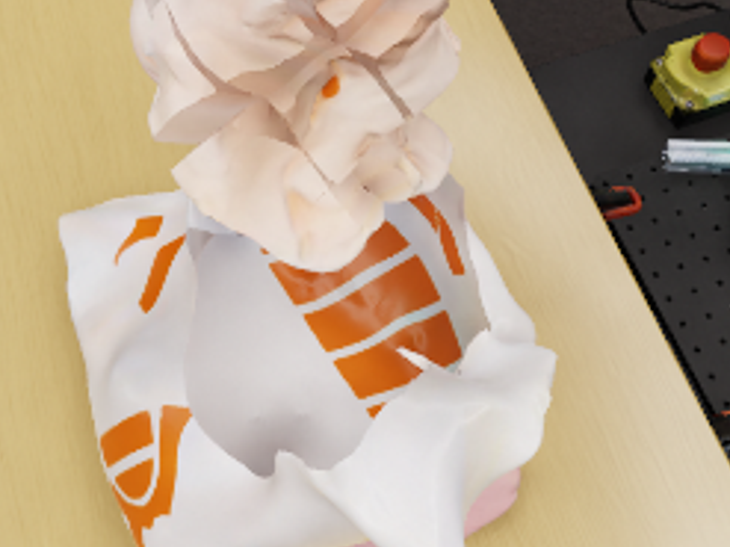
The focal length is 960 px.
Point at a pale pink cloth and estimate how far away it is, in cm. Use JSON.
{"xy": [279, 134], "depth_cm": 48.2}
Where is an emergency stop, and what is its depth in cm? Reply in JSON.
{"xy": [710, 66], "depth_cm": 94.0}
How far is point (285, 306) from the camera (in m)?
0.765
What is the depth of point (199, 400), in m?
0.733
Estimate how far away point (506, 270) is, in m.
0.778
